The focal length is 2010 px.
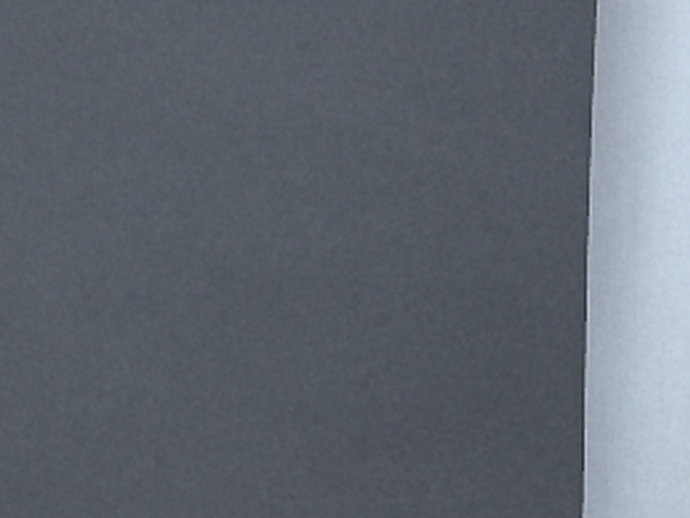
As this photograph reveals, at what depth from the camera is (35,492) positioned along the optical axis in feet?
0.614

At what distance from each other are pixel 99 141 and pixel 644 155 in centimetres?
6.1

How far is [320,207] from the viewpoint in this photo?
189mm

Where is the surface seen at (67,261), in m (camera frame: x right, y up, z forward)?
(-0.026, 0.000, 0.186)

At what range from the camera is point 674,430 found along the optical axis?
0.216 m

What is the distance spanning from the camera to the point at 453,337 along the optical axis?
191 mm

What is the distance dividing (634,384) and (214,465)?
5.1cm

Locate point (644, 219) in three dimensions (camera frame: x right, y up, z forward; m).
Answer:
(0.031, 0.004, 0.215)

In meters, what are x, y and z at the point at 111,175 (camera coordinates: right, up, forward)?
(-0.022, 0.008, 0.186)

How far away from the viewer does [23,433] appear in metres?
0.187

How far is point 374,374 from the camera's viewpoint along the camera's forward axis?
0.624 ft

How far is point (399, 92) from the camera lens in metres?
0.189

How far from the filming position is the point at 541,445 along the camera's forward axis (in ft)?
0.631

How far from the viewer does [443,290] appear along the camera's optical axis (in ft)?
0.625
